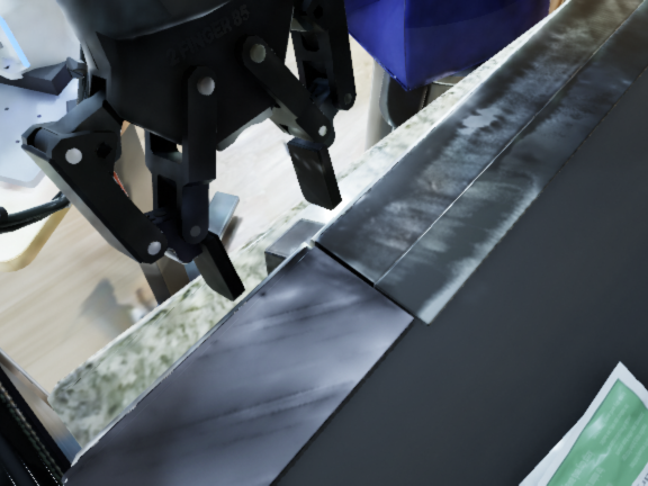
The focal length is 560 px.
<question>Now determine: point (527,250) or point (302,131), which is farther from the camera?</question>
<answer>point (302,131)</answer>
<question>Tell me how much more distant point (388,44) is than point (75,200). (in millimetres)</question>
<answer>811</answer>
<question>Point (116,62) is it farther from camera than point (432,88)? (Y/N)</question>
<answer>N</answer>
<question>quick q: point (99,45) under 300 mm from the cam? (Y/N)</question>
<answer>Y</answer>
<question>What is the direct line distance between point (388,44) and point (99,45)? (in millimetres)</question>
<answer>899</answer>
